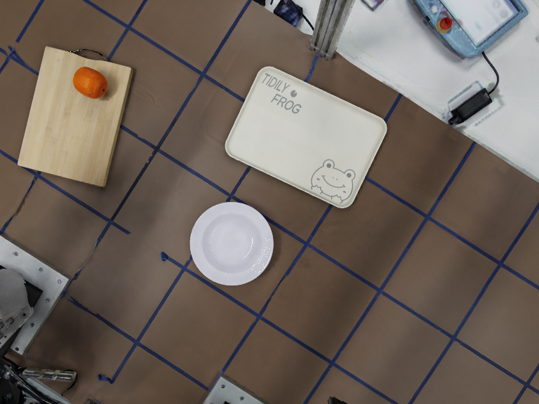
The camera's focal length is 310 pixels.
the small adapter located at [463, 114]-the orange located at [86, 76] closer to camera: orange
the cream tray located at [315, 121] real-world length (centimetres): 38.2
measured distance the small adapter located at [463, 114] to the cream tray located at [315, 121] (centimetres): 43.9
the cream tray located at [315, 121] real width (centimetres): 26.7
estimated width of the white round plate located at [227, 243] (centimetres): 21.9
depth reading for the cream tray located at [315, 121] (centimetres): 84.5
